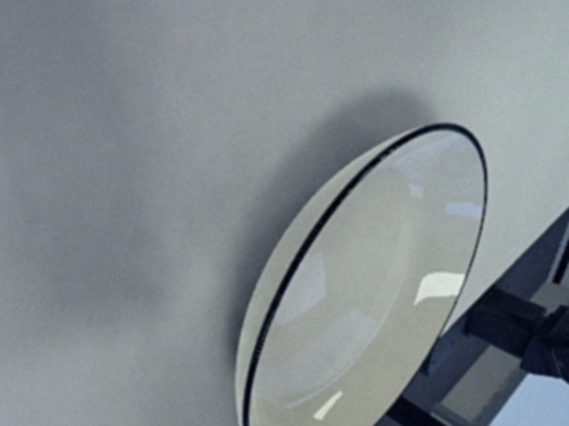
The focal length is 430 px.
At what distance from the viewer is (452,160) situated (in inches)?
8.80

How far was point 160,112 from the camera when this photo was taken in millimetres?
126

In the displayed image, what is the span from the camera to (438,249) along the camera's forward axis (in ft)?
0.888

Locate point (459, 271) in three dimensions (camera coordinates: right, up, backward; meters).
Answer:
(0.103, -0.037, -0.276)

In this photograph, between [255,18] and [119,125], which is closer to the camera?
[119,125]

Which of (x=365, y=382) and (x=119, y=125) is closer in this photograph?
(x=119, y=125)

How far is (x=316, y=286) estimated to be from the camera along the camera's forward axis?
0.664ft

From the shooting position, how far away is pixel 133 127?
121 millimetres

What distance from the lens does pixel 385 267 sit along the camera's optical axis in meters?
0.248

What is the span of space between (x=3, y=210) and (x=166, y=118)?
5.1cm

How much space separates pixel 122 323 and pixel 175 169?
0.180ft

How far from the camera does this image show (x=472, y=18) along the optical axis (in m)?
0.242

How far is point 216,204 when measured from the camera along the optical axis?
15.3 centimetres

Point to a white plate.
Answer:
(374, 270)

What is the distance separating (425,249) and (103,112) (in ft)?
0.685

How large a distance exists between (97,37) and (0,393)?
10.2cm

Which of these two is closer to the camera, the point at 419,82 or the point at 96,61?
the point at 96,61

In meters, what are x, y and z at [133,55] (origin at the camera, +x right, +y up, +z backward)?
(-0.040, 0.041, -0.115)
